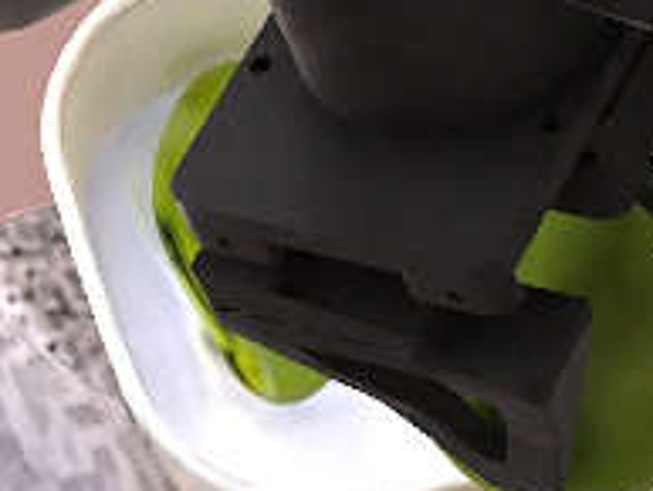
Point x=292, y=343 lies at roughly 72 centimeters from the camera.
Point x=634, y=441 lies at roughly 76 centimeters from the camera.
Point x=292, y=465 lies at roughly 92 centimeters from the camera.
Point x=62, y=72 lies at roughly 90 centimeters from the camera.
